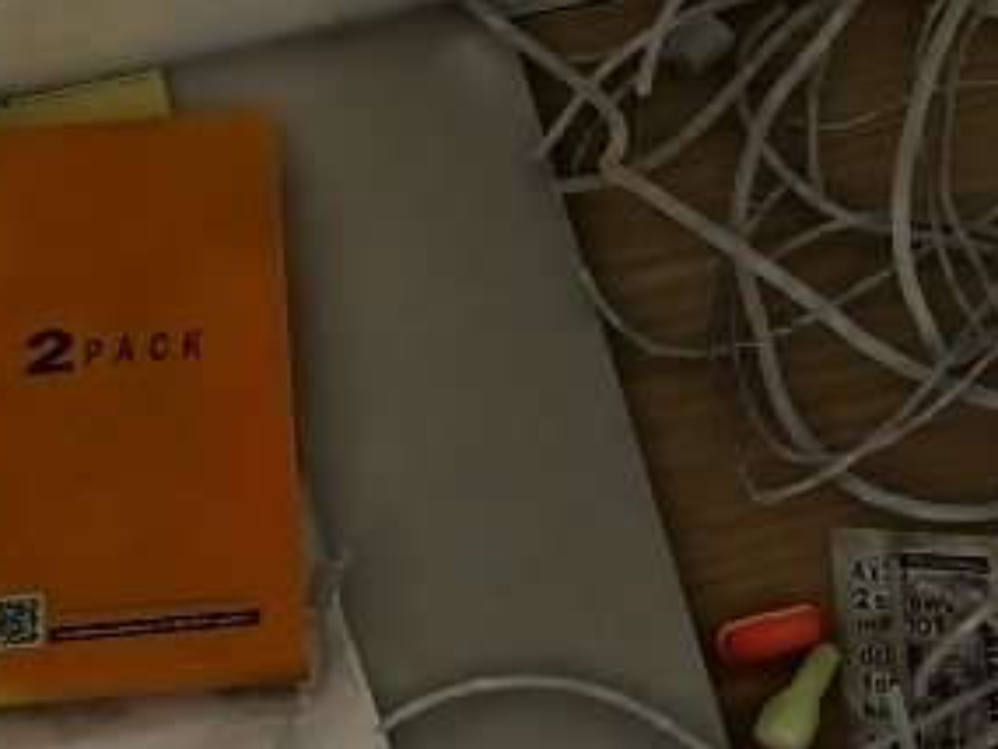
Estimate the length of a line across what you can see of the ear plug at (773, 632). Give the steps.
Physical size ≈ 2.8 cm
Opposite edges: (718, 646), (819, 621)
Size in pixels = √((819 - 718)² + (646 - 621)²) = 104 px
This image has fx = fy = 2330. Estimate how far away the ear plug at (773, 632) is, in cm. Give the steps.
Distance from the camera = focal length × physical size / size in pixels = 2330 × 2.8 / 104 = 62.7 cm
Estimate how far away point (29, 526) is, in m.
0.610
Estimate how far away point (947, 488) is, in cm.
64.6
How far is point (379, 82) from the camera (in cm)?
68.2
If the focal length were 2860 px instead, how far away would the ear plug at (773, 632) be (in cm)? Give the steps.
Distance from the camera = focal length × physical size / size in pixels = 2860 × 2.8 / 104 = 77.0 cm
